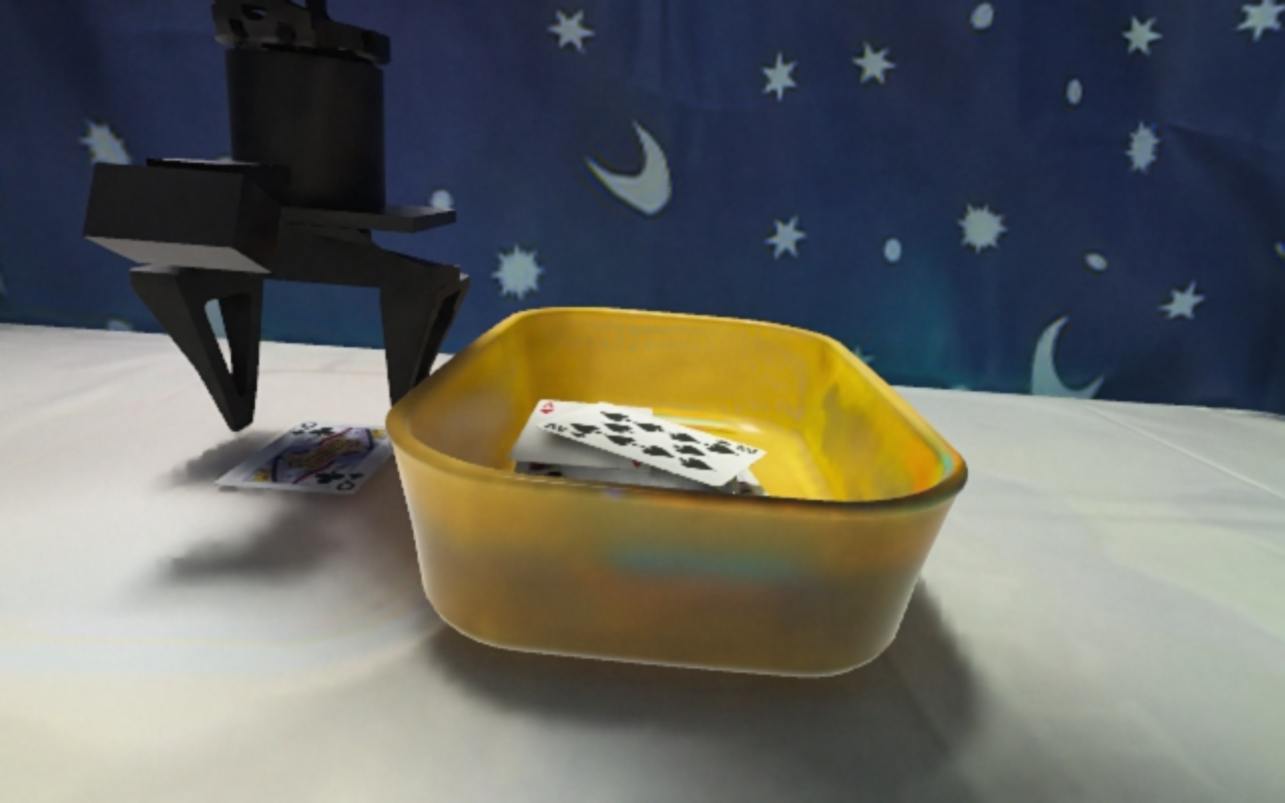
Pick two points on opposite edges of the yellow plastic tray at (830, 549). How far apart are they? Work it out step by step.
Actual span: about 13.8 cm
Edge pixels: (397, 464), (947, 514)
Span in pixels = sqrt((947 - 397)^2 + (514 - 464)^2) = 552 px
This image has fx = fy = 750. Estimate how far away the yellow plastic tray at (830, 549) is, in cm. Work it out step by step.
Depth = focal length * actual span / span in pixels = 750 * 13.8 / 552 = 18.8 cm
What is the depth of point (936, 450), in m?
0.221
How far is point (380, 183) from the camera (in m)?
0.304
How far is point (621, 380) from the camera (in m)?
0.418
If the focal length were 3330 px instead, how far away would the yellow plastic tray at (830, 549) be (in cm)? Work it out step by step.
Depth = focal length * actual span / span in pixels = 3330 * 13.8 / 552 = 83.2 cm
